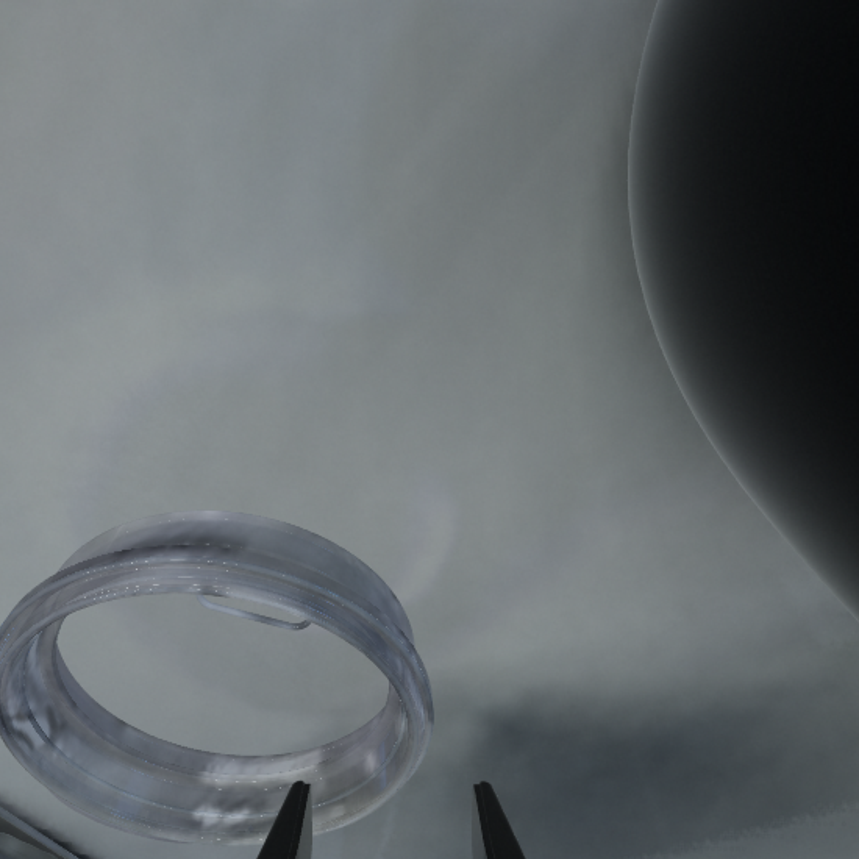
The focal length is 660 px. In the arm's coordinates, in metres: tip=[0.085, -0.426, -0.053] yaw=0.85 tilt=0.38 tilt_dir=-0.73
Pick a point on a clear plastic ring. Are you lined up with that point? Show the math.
Clear plastic ring: at (96, 697)
Going straight down, the gripper lands at: (392, 712)
Offset right in the image ≈ -0.056 m
Offset up in the image ≈ 0.004 m
Image right, in the arm's axes = (cos(yaw), sin(yaw)) = (cos(0.85), sin(0.85)) = (0.660, 0.751)
Image up, in the arm's axes = (-sin(yaw), cos(yaw)) = (-0.751, 0.660)
Move = offset right * image right + offset up * image up = -0.056 * (0.660, 0.751) + 0.004 * (-0.751, 0.660) = (-0.040, -0.039) m
Goal = tip + move = (0.085, -0.426) + (-0.040, -0.039) = (0.045, -0.465) m
Length of the move = sqrt((-0.040)^2 + (-0.039)^2) = 0.056 m
Lined up (within 0.02 m)? 0.056 >= 0.02, so no
